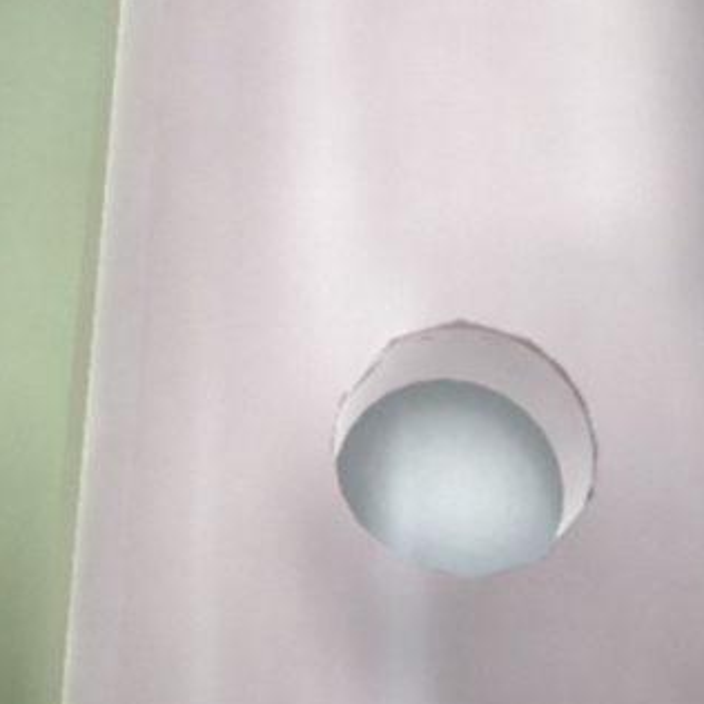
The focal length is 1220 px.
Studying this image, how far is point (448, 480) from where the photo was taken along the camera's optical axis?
2.69 inches

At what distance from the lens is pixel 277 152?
2.39 inches

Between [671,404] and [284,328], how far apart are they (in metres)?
0.018

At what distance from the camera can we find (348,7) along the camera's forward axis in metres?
0.063

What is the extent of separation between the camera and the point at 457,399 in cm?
7.0

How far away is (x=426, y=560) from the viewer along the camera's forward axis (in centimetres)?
6.7

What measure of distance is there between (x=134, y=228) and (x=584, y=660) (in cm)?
3.1

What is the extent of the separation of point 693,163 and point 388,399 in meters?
0.021

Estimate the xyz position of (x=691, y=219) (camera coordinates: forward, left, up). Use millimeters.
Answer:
(61, -17, 7)

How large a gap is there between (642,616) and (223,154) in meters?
0.030

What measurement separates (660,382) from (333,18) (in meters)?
0.025

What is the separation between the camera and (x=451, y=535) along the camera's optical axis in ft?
0.220

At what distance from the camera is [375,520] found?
6.8 centimetres

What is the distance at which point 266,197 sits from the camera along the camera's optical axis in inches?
2.36

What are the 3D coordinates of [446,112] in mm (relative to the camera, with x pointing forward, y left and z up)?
(60, -5, 12)

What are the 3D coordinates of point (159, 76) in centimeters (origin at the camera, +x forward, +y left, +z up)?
(6.6, 1.1, 1.5)

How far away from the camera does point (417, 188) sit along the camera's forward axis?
59mm
